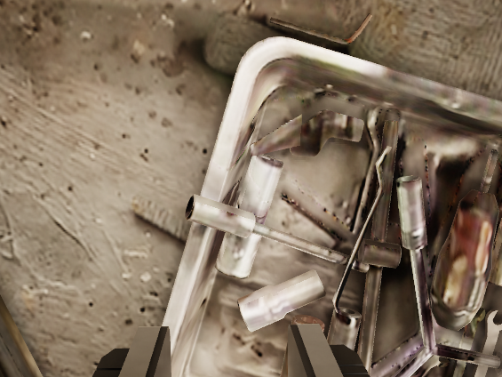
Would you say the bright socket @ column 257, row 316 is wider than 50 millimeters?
no
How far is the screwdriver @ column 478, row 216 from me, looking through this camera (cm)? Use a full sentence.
The screwdriver @ column 478, row 216 lies at roughly 48.2 centimeters from the camera.
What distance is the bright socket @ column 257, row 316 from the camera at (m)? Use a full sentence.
In camera coordinates, the bright socket @ column 257, row 316 has a depth of 0.490 meters.
